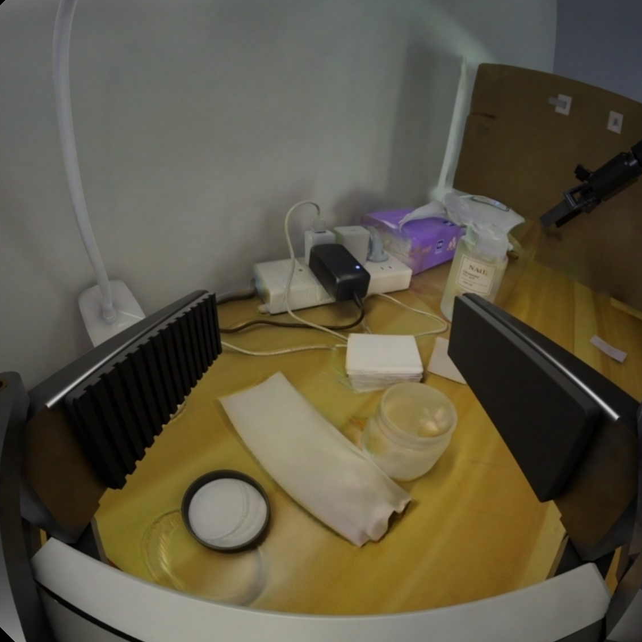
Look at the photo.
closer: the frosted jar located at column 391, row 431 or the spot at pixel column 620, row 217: frosted jar located at column 391, row 431
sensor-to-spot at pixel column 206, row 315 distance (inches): 3.5
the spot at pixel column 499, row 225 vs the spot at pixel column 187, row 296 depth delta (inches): 15.2
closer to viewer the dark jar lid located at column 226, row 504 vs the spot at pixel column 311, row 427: dark jar lid located at column 226, row 504
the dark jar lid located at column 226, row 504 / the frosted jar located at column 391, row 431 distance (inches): 4.2
